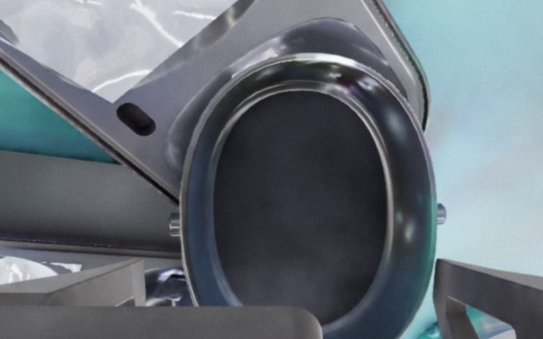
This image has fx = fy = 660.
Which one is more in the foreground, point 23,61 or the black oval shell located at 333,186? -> Point 23,61
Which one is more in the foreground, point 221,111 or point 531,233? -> Point 221,111
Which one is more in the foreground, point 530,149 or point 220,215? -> Point 220,215
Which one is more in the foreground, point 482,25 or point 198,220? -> Point 198,220
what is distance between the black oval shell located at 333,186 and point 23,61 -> 10.0 cm
